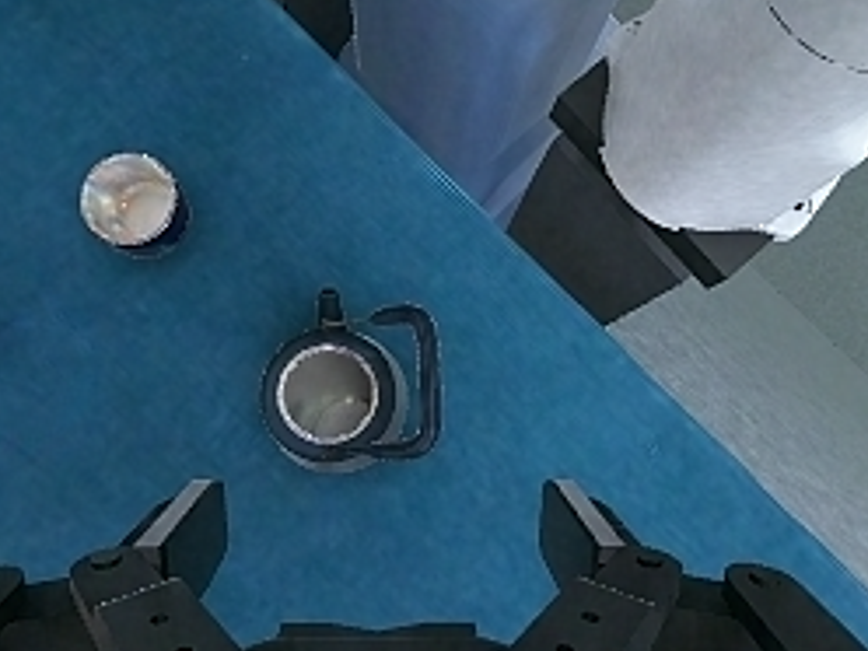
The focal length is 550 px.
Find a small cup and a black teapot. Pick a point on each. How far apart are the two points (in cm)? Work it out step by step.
Small cup: pixel (124, 211), depth ≈ 38.0 cm
Black teapot: pixel (355, 418), depth ≈ 37.3 cm
Offset across the image ≈ 21.5 cm
Depth offset = 38.0 - 37.3 = 0.7 cm
Straight-line distance = √(offset across the image² + depth offset²) = √(21.5² + 0.7²) = 21.5 cm
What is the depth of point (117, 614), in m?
0.08
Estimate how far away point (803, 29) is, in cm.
23.4
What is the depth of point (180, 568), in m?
0.12
